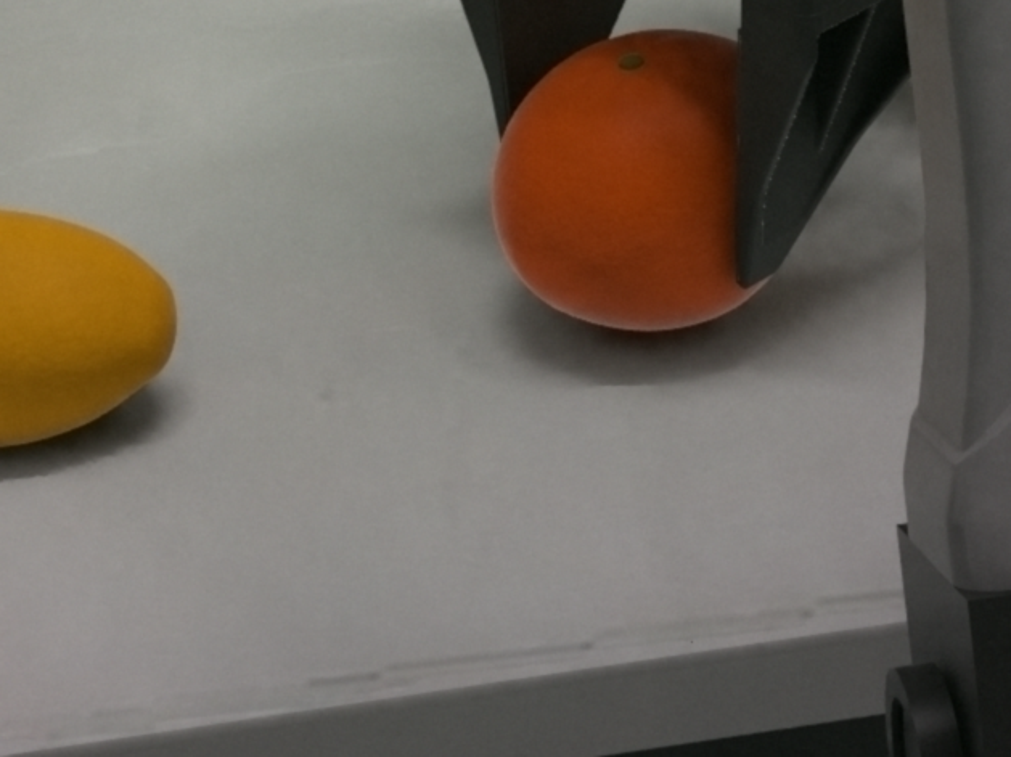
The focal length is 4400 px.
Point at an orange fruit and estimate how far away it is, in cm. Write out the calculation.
Position in the image: (661, 208)
Edges: (602, 40), (642, 329)
Apparent span = √((642 - 602)² + (329 - 40)²) = 292 px
Physical span ≈ 7.0 cm
Distance from the camera = focal length × physical span / apparent span = 4400 × 7.0 / 292 = 105.5 cm
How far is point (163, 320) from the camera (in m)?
1.032
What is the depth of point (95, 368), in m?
1.023
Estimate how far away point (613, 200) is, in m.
1.024
